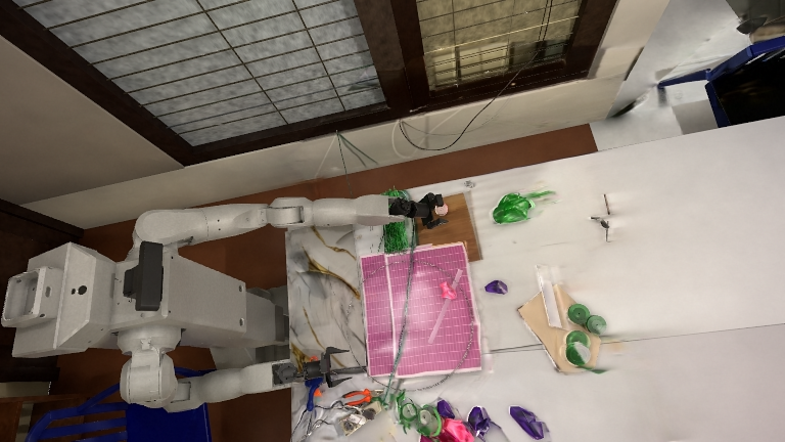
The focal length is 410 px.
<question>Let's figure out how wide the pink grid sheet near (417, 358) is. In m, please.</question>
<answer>0.33 m wide.</answer>
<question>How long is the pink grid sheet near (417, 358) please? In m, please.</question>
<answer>That's around 0.48 m.</answer>
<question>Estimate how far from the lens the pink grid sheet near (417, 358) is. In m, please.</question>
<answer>It's about 1.54 m away.</answer>
